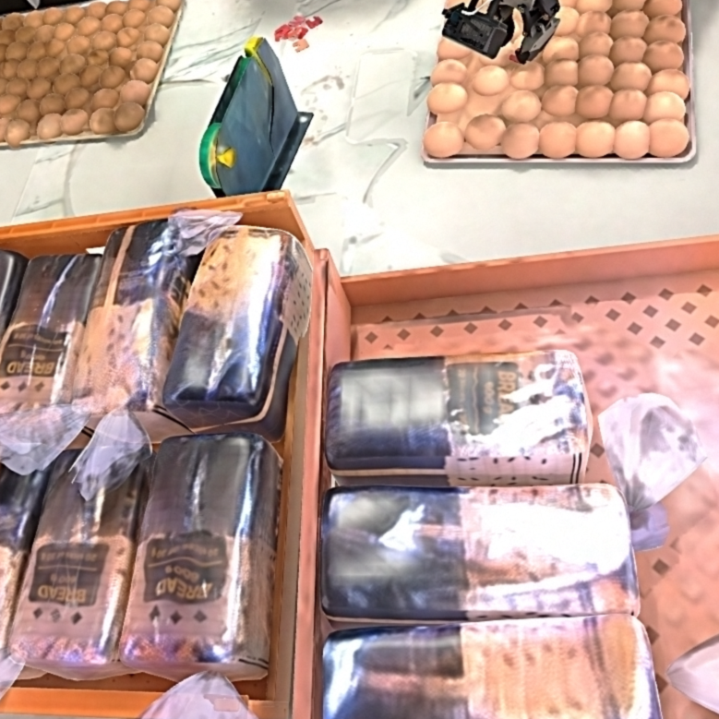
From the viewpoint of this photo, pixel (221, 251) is 757 mm away.
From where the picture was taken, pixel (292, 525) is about 703 mm away.
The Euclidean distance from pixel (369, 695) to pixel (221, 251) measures 466 mm.
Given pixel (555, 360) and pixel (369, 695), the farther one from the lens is pixel (555, 360).
